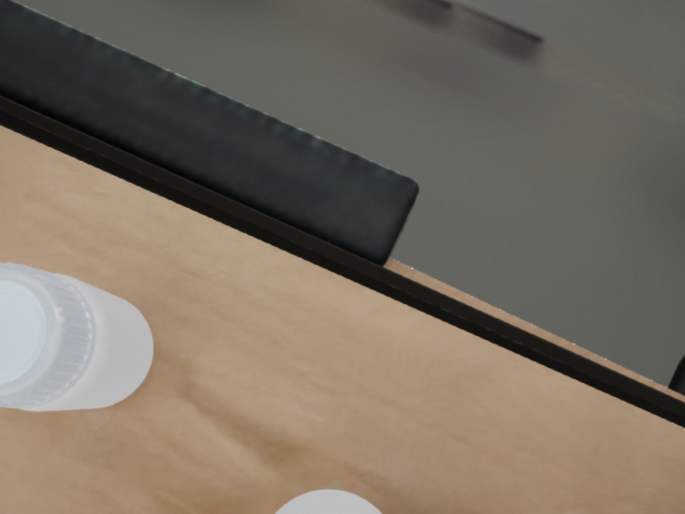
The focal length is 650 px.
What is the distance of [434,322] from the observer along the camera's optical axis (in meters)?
0.199

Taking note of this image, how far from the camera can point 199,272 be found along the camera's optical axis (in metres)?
0.202

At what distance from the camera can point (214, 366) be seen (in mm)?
196

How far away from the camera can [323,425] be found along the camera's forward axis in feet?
0.632

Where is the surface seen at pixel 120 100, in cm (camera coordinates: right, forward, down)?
(-12.2, 36.0, -8.5)

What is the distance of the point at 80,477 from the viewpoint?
0.190 m

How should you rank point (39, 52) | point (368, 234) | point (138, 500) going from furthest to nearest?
point (39, 52) > point (368, 234) > point (138, 500)

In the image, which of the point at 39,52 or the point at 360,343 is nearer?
the point at 360,343

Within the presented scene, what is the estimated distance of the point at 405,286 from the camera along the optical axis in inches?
13.00

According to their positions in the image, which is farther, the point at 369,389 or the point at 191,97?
the point at 191,97

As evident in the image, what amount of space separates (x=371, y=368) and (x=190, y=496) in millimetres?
65

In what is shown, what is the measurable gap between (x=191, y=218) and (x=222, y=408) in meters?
0.060

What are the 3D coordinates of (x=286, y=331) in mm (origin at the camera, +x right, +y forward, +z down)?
(-17, 199, 23)

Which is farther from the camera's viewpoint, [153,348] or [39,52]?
[39,52]

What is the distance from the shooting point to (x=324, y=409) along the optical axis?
194mm

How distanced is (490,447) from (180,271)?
0.109 m

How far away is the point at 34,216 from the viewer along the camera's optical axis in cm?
20.6

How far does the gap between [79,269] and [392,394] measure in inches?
4.11

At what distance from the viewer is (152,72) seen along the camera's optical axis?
364 mm

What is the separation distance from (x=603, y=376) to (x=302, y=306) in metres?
0.191

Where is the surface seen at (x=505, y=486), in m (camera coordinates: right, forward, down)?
(0.048, 0.189, 0.067)

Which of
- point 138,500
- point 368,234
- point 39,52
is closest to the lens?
point 138,500

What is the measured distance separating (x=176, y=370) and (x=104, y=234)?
0.160ft
